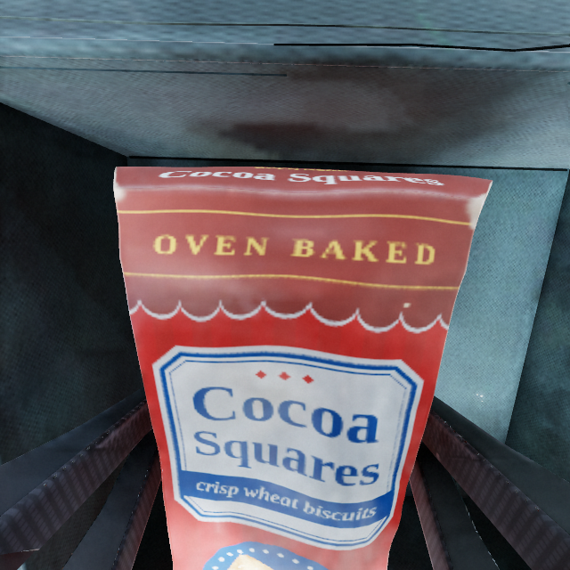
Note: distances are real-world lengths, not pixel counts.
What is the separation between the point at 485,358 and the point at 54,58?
0.185 m

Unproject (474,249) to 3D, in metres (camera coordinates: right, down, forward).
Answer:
(0.086, -0.016, 0.132)

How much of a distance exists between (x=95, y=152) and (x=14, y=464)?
3.85 inches

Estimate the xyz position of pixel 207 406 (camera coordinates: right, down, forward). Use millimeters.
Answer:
(-15, 24, 56)

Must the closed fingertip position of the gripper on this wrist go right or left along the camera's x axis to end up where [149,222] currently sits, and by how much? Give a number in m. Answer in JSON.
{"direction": "left", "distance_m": 0.022}

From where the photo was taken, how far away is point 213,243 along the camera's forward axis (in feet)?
0.146

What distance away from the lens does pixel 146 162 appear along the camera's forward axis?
0.125 m

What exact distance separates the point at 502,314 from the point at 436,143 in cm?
9.3

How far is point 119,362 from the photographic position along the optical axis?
12.4 centimetres

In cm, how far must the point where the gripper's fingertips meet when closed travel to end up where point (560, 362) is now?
12.2

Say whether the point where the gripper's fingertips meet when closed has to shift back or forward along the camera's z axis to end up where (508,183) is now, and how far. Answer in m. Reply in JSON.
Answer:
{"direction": "forward", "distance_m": 0.031}

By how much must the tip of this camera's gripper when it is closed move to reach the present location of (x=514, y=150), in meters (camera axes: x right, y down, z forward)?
(0.078, -0.082, 0.005)

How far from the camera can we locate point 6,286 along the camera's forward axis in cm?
7.3

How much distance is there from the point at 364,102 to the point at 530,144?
0.217 ft

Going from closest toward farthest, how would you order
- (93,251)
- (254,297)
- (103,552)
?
(254,297)
(103,552)
(93,251)

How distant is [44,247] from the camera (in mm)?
83

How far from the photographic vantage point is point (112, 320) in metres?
0.118

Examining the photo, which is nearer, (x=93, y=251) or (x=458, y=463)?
(x=458, y=463)

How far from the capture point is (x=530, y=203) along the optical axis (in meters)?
0.127

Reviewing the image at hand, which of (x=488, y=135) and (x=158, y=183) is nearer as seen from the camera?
(x=158, y=183)

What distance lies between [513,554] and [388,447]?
15.4 cm

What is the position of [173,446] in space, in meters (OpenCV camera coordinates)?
(-0.023, 0.034, 0.061)

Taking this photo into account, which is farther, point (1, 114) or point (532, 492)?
point (1, 114)

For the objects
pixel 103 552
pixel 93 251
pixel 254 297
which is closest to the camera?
pixel 254 297

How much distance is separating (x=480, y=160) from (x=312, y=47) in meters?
0.100

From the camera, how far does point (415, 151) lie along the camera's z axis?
0.343 ft

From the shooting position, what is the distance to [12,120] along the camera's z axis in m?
0.073
